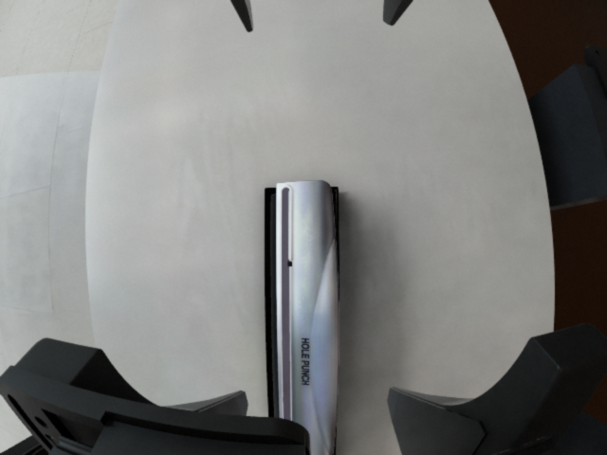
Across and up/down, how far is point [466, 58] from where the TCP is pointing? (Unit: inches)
Right 6.0 inches, up 8.0 inches.

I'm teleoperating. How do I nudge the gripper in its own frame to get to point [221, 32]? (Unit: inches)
Left 3.7 inches, up 8.8 inches, forward 8.5 inches.

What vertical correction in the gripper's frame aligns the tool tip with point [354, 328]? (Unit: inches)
Down 1.2 inches.

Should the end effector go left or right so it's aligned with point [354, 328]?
Right.

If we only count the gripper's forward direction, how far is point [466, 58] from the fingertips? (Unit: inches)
7.7 inches.

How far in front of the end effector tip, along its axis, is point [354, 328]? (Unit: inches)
3.8 inches.

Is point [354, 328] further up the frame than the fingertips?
Yes.

